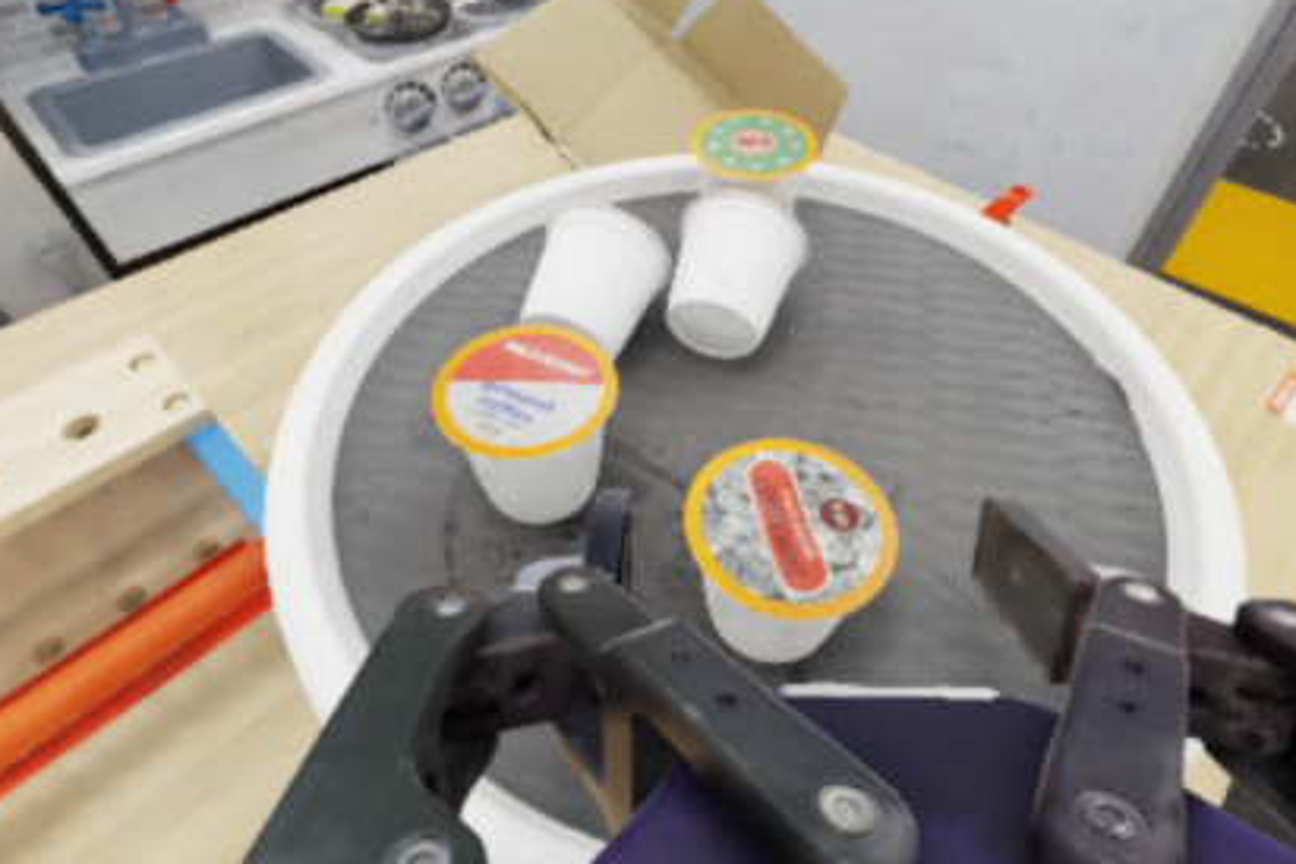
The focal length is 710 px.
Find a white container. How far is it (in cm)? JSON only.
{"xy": [774, 591], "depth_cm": 15.8}
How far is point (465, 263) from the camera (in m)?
0.296
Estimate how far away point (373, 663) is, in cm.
9.4
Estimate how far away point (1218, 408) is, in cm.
48.7
